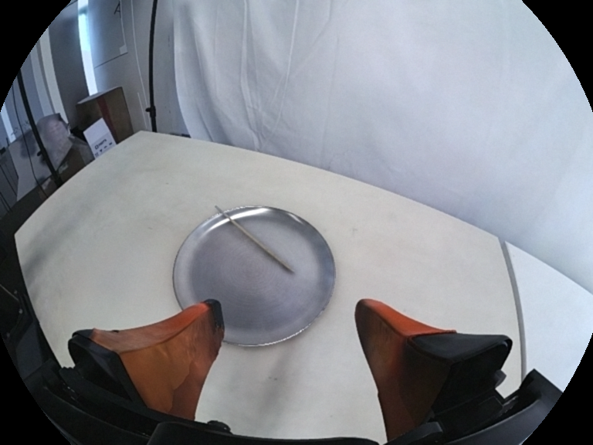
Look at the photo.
**Question:** Of the spot at pixel (313, 222) and the spot at pixel (175, 157), which has the smaller depth?
**Answer:** the spot at pixel (313, 222)

**Question:** The spot at pixel (58, 180) and the spot at pixel (122, 230): which is further from the camera?
**Answer:** the spot at pixel (58, 180)

**Question:** Work out how far the spot at pixel (150, 159) is from the camera's viewpoint.
**Answer:** about 55.7cm

**Question:** please estimate depth for the spot at pixel (437, 280)
**Answer:** about 34.3cm

**Question:** What's the depth to the spot at pixel (259, 225)?
**Answer:** about 40.5cm

